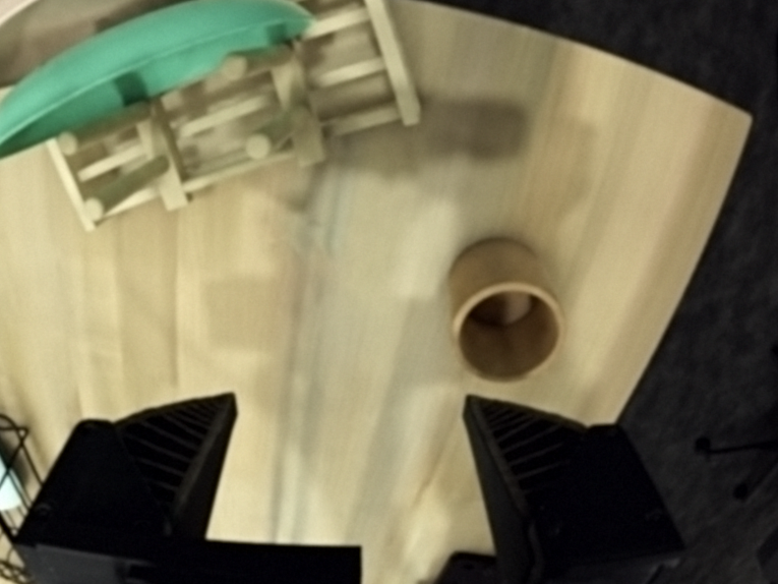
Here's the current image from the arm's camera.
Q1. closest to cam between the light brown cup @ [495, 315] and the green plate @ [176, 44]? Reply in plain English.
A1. The green plate, I think.

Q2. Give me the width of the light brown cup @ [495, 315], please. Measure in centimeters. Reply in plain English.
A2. 5.5 cm

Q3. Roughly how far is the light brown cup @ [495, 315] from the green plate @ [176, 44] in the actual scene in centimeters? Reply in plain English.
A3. About 24.0 cm, straight-line.

